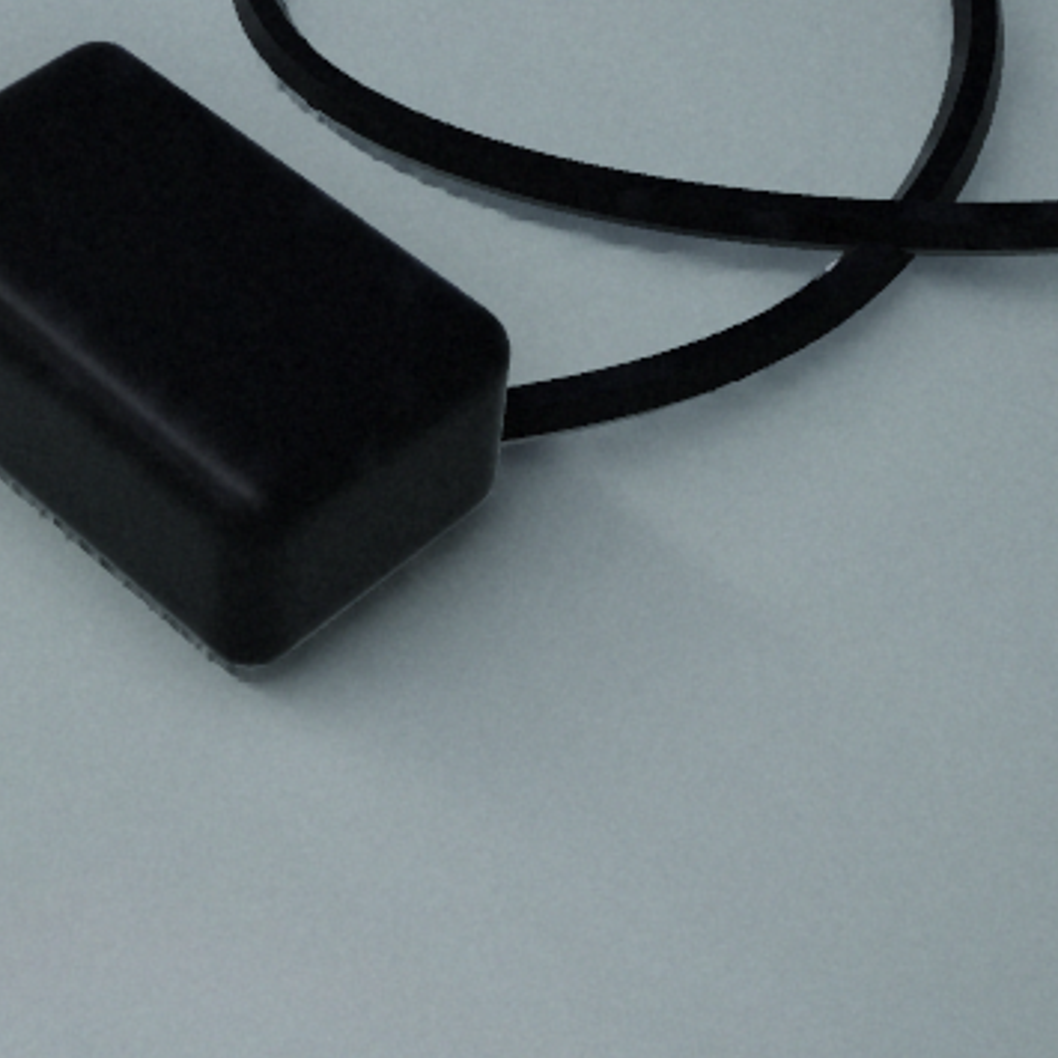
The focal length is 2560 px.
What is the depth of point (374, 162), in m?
0.238
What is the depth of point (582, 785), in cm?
19.3
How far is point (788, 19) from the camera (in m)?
0.253
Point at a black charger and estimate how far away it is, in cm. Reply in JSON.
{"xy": [293, 379], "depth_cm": 18.9}
